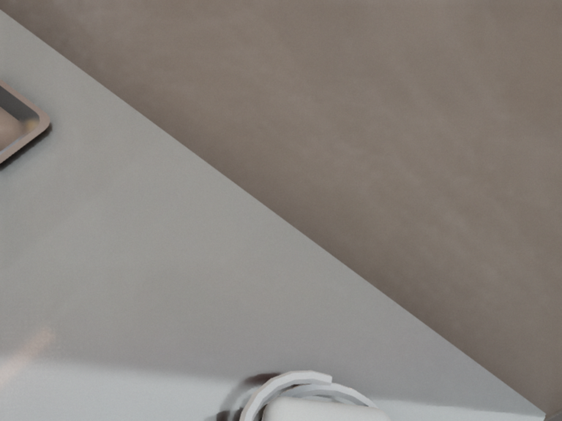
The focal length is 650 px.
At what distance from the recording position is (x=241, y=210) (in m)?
0.28

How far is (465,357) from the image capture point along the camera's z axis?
0.25 meters

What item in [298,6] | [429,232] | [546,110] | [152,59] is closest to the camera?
[546,110]

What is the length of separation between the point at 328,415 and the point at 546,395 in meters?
0.10

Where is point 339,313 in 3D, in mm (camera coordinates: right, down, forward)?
(23, 41, 259)

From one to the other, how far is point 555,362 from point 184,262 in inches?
5.66

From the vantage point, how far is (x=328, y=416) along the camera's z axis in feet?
0.60

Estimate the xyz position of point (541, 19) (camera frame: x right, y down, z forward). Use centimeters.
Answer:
(5.6, -4.1, 14.0)

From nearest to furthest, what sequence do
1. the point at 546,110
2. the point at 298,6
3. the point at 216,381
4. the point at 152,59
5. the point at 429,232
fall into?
1. the point at 546,110
2. the point at 298,6
3. the point at 429,232
4. the point at 216,381
5. the point at 152,59

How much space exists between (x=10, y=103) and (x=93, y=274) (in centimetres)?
9.6

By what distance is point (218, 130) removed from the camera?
0.27 metres

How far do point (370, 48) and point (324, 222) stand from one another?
0.309 feet

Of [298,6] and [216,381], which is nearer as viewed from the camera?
[298,6]

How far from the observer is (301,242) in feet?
0.90

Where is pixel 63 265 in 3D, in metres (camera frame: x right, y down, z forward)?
(-0.088, 0.022, 0.260)

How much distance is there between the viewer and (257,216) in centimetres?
28.0

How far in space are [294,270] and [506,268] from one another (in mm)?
92

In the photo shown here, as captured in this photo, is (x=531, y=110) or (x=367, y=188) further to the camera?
(x=367, y=188)

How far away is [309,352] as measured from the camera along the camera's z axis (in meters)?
0.25

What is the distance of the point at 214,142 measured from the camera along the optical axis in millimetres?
275

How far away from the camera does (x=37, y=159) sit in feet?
0.94

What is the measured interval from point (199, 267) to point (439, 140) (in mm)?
120

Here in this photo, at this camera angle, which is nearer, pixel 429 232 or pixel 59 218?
pixel 429 232
